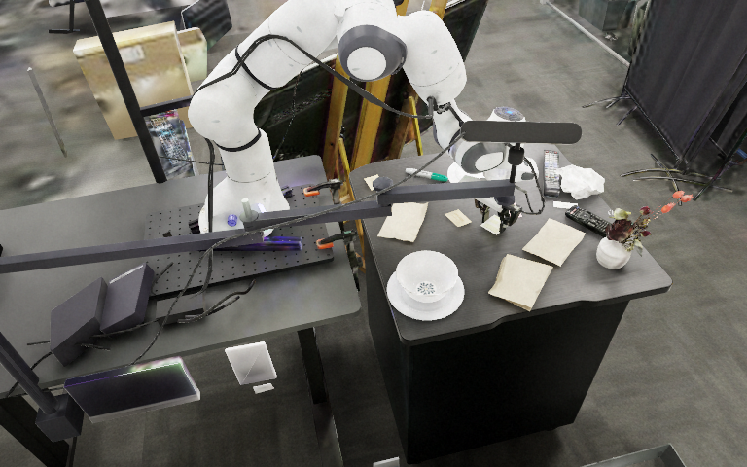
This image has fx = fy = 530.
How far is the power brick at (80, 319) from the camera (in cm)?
109.0
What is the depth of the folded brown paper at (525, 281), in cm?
129.0
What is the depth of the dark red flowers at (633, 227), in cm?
131.1
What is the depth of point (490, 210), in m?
1.51
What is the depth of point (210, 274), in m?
1.20
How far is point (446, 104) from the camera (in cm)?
117.3
